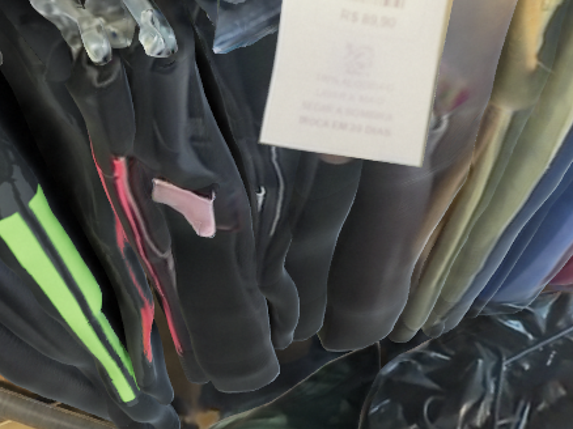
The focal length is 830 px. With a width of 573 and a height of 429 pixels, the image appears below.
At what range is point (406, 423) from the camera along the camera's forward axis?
101.6 centimetres

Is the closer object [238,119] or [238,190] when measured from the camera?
[238,119]

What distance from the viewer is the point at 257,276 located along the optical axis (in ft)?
2.127

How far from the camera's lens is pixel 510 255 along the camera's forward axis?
2.977ft

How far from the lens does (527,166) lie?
1.992 feet

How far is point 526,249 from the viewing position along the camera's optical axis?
898mm

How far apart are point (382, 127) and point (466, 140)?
308mm

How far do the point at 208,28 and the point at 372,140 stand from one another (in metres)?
0.138

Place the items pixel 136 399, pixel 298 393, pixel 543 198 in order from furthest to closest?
pixel 298 393 > pixel 136 399 > pixel 543 198

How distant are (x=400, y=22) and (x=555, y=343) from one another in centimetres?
94.3

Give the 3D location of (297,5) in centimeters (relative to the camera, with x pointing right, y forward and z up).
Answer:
(0.4, 27.6, 7.0)

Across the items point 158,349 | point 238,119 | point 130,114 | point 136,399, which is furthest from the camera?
point 158,349

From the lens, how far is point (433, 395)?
1034 mm

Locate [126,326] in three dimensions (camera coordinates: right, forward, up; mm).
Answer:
(-138, 721, -96)

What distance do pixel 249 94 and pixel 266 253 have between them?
0.207m

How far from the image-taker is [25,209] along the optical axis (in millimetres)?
457

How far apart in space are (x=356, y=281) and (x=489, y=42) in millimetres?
375

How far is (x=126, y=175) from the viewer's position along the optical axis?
45.8cm

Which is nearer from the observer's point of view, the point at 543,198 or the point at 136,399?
the point at 543,198

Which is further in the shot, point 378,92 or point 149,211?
point 149,211

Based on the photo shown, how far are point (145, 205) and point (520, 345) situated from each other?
0.741m

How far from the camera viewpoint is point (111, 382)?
768 mm

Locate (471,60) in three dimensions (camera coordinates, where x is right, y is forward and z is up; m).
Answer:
(0.098, 0.436, 0.081)
